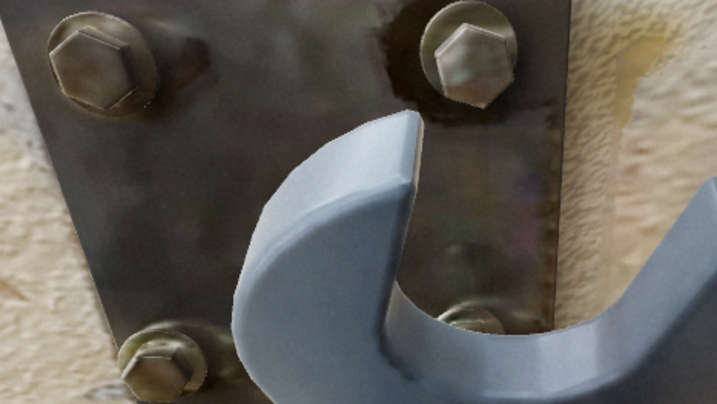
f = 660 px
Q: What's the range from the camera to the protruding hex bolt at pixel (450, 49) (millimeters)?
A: 121
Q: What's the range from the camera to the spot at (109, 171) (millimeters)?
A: 159
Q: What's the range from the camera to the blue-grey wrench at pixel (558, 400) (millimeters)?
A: 44
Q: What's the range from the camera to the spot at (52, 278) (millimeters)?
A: 177
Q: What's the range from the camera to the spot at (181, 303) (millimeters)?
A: 170
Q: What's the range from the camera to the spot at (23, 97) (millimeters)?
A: 160
